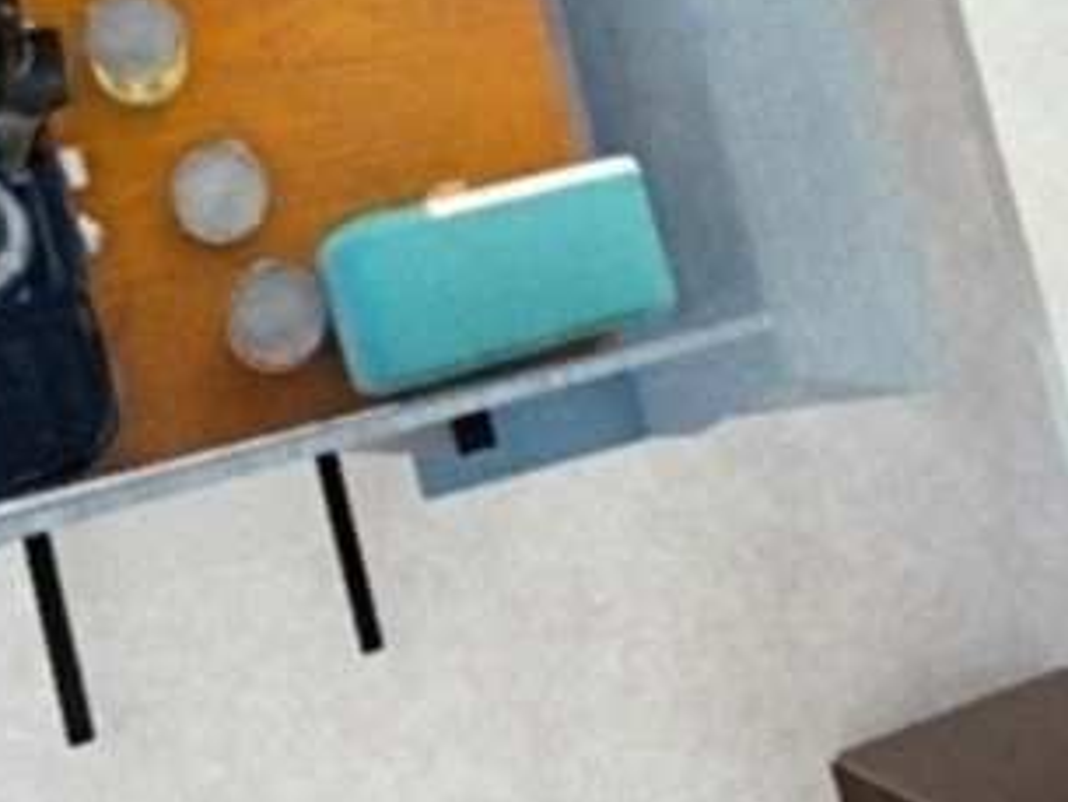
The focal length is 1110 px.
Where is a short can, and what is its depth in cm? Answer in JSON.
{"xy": [236, 194], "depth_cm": 79.9}
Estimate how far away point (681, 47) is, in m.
0.89
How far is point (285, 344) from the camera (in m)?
0.74
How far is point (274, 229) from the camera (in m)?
0.83
